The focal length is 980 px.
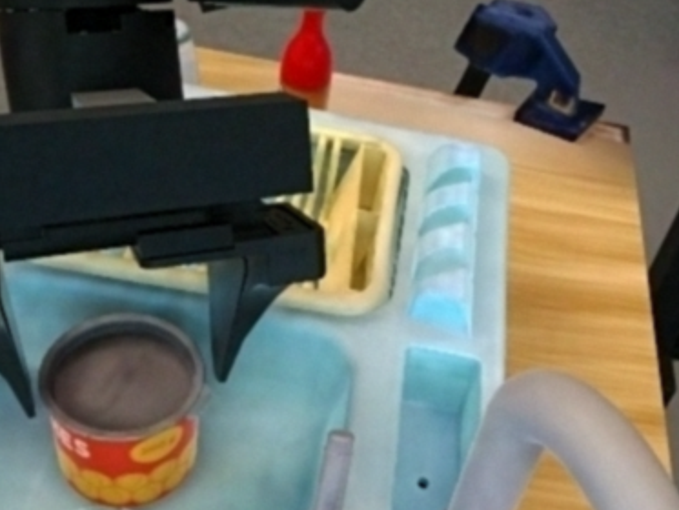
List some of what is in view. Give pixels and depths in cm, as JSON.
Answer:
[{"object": "yellow dish rack", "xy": [343, 214], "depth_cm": 51.6}, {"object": "grey faucet handle", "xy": [341, 447], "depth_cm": 31.0}, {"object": "blue clamp", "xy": [503, 40], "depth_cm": 70.0}]

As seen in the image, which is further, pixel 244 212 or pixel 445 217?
pixel 445 217

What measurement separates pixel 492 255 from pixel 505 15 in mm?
271

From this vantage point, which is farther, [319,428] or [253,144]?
[319,428]

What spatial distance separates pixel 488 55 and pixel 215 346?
38.2 centimetres

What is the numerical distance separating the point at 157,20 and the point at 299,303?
163 mm

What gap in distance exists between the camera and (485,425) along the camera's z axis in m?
0.26

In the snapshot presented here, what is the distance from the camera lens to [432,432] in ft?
1.50

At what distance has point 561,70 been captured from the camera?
69.9 cm

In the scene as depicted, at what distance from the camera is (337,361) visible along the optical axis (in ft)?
1.46

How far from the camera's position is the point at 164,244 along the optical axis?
0.31m

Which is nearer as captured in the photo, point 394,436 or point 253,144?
point 253,144

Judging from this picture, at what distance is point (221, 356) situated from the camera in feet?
1.34

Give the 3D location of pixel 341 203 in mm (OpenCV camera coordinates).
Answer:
(1, -28, 529)

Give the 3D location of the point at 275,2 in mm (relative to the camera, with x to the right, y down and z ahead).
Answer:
(-19, -75, 297)

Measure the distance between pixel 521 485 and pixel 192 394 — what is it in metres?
0.18

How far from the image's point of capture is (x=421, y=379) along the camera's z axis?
1.504ft

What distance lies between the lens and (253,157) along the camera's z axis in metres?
0.26
